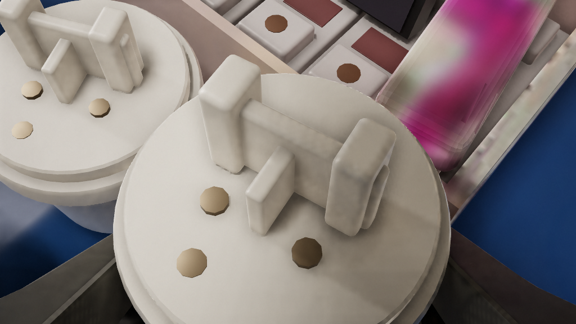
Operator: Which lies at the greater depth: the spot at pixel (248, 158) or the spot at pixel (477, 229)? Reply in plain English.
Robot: That's the spot at pixel (477, 229).
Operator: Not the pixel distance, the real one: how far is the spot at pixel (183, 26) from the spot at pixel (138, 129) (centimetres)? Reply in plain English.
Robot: Roughly 4.6cm in a straight line.
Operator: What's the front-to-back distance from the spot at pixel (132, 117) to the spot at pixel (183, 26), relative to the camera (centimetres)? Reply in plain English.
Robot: My estimate is 3.5cm.
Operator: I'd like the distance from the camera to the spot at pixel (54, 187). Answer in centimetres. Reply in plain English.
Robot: The camera is 11.4cm from the spot at pixel (54, 187).
